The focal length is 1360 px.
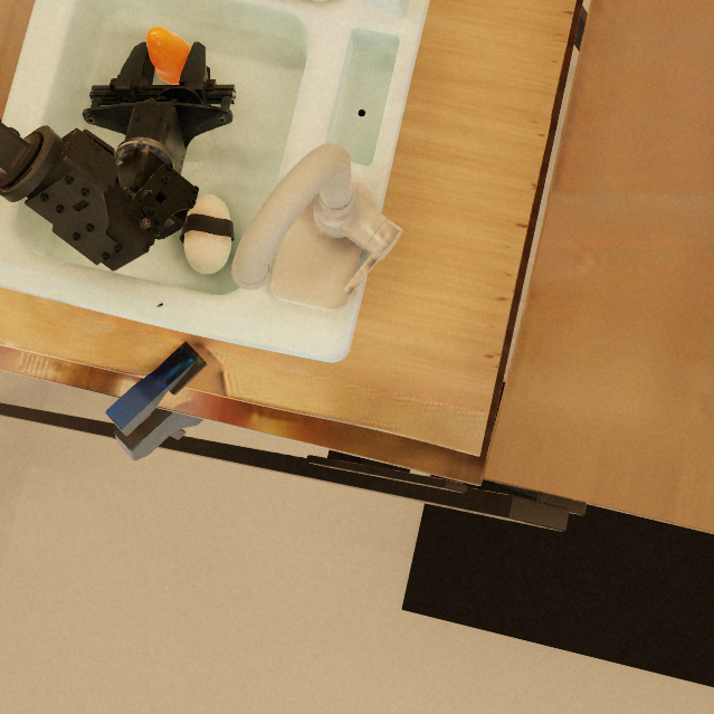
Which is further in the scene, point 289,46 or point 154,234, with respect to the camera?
point 289,46

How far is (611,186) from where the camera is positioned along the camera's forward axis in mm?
890

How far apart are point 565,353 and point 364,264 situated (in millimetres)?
143

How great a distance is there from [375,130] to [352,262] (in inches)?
4.42

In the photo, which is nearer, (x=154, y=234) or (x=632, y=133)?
(x=154, y=234)

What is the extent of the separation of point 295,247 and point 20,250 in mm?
182

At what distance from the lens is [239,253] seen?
2.352 feet

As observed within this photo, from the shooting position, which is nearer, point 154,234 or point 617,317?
point 154,234

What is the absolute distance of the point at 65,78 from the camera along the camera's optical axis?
3.008ft

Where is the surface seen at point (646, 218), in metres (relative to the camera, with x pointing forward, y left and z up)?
(0.887, -0.187, 0.090)

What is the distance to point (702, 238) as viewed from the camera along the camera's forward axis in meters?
0.885

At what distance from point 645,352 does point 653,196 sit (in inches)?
4.04

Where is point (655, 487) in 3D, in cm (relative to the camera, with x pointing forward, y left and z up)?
(86.6, -18.5, -8.1)

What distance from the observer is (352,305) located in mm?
877

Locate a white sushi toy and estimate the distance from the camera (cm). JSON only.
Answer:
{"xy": [217, 228], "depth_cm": 91.0}

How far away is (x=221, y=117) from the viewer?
0.880m

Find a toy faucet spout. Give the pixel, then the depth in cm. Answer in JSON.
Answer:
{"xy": [331, 162], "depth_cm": 71.4}

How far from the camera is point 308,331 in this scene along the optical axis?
87.5 cm

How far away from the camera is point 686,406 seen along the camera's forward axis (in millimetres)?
872
